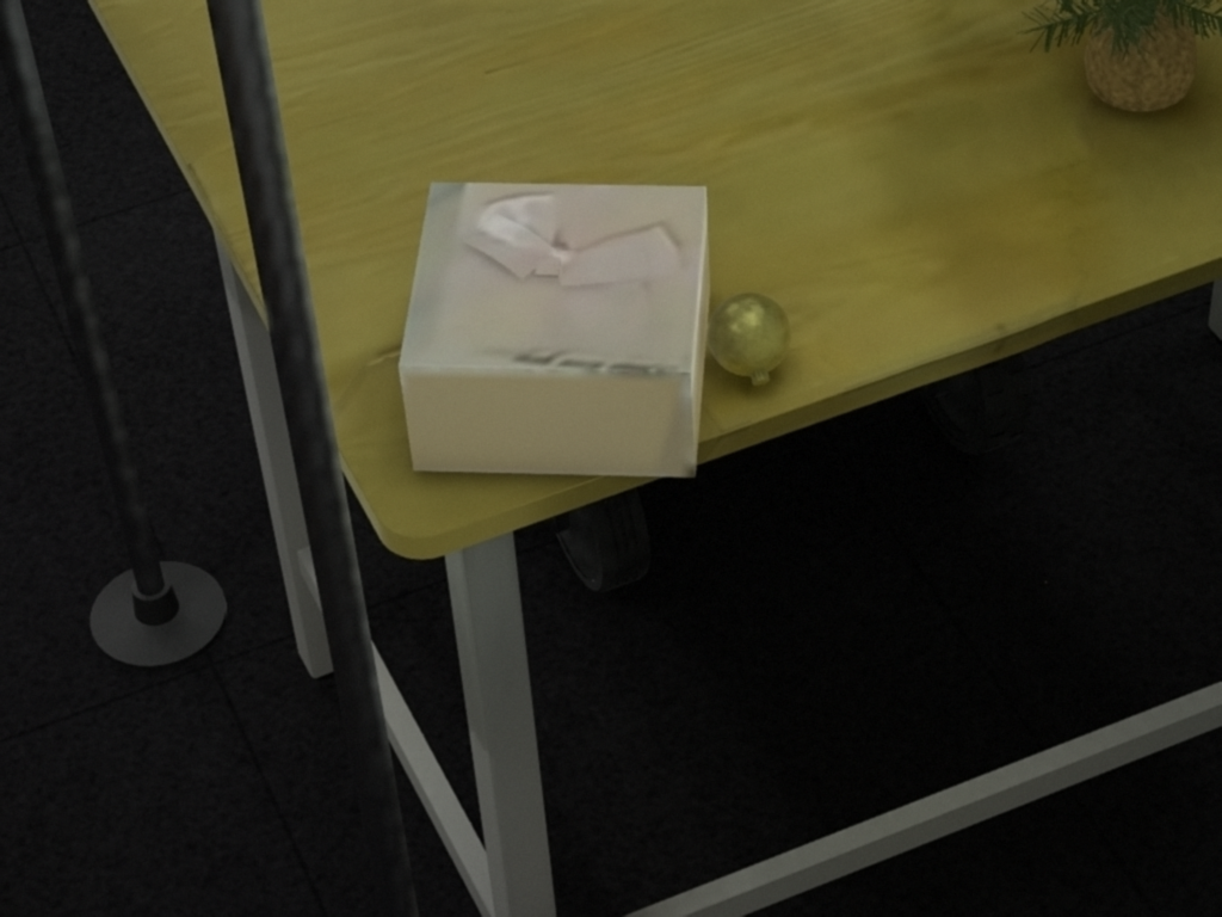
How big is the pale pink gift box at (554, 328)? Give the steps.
Actual size ~ 17.1 cm
Edges: (405, 325), (706, 332)
Apparent size = sqrt((706 - 405)**2 + (332 - 325)**2) = 301 px
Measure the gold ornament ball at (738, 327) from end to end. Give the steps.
Actual size ~ 4.9 cm
Edges: (713, 312), (785, 355)
Apparent size = sqrt((785 - 713)**2 + (355 - 312)**2) = 84 px
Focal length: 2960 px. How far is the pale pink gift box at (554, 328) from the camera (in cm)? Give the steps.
Distance = focal length * actual size / apparent size = 2960 * 17.1 / 301 = 168.2 cm
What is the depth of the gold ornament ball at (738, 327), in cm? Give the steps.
Distance = focal length * actual size / apparent size = 2960 * 4.9 / 84 = 172.7 cm
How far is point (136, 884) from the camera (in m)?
2.42
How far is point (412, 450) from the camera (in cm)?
169.5
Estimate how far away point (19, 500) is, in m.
2.72
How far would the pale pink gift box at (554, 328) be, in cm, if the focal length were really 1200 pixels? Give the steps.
Distance = focal length * actual size / apparent size = 1200 * 17.1 / 301 = 68.2 cm
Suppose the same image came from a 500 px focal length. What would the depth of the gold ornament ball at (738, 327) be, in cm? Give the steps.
Distance = focal length * actual size / apparent size = 500 * 4.9 / 84 = 29.2 cm
